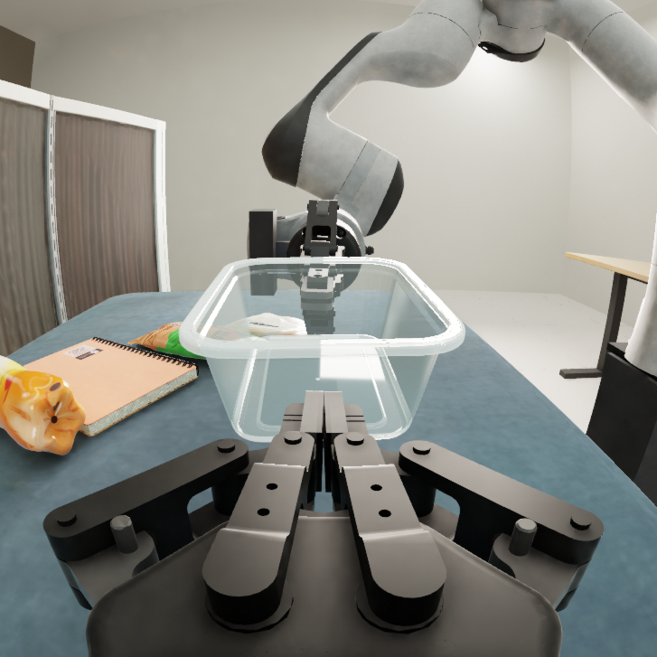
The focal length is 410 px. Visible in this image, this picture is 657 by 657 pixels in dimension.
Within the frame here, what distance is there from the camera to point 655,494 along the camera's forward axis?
44.3cm

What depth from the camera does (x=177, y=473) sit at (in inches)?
3.67

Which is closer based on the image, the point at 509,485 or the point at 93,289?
the point at 509,485

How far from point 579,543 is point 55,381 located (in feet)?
1.09

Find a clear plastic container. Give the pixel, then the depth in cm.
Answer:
(299,307), 27.3 cm

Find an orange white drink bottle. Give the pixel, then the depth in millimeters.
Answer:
[43,403], 251 millimeters

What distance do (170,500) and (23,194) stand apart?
72.8 cm

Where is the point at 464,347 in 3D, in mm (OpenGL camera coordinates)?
(185, -25, -536)

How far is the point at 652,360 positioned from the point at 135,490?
0.58 metres

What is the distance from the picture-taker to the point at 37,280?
2.017ft

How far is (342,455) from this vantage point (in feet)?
0.34

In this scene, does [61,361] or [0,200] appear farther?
[0,200]

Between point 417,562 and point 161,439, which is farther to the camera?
point 161,439

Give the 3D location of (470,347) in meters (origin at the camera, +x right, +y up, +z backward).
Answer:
(0.193, -0.025, -0.536)

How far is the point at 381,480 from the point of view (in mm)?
85

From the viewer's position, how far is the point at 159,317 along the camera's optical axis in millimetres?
666

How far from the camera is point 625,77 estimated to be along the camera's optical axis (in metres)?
0.37

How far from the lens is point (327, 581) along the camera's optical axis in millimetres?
63

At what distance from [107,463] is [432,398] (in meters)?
0.30
